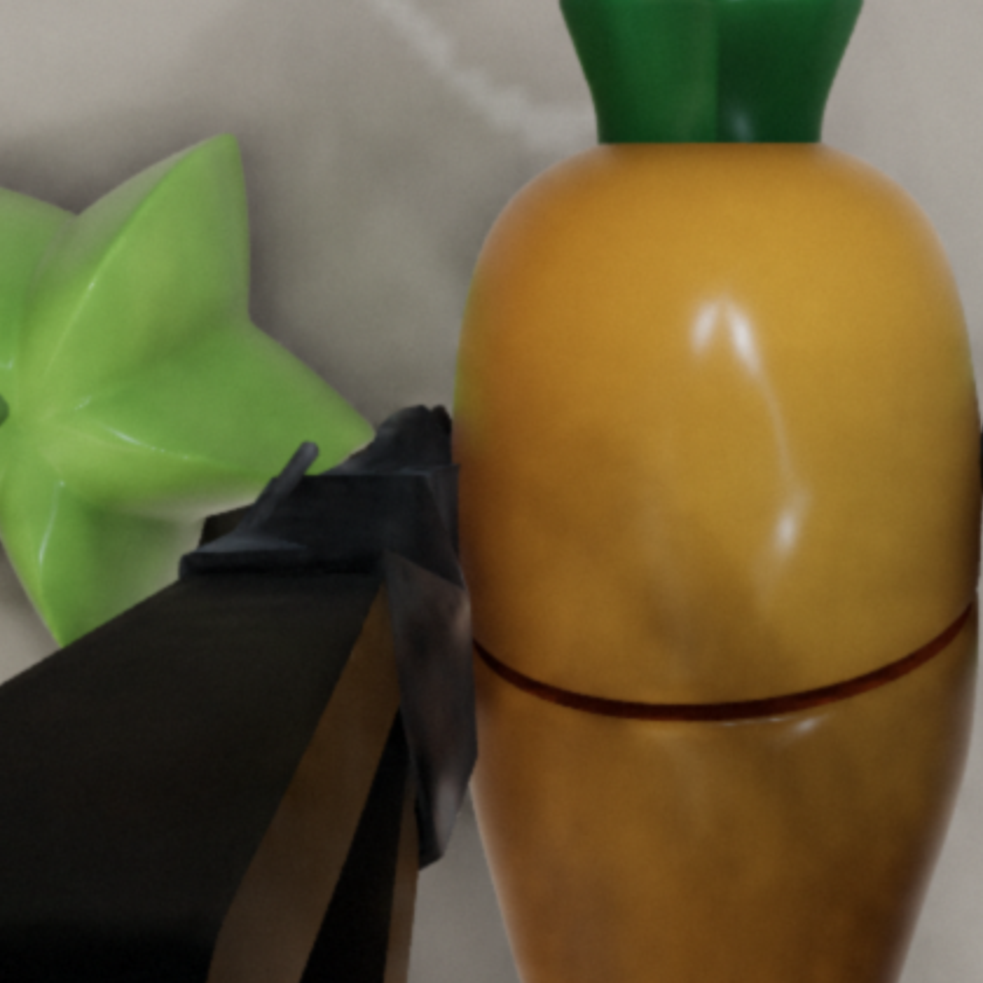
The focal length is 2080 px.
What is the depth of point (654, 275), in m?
0.128
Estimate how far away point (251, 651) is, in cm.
10.5
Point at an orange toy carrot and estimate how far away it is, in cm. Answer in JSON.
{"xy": [668, 328], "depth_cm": 12.7}
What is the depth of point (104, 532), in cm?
16.9
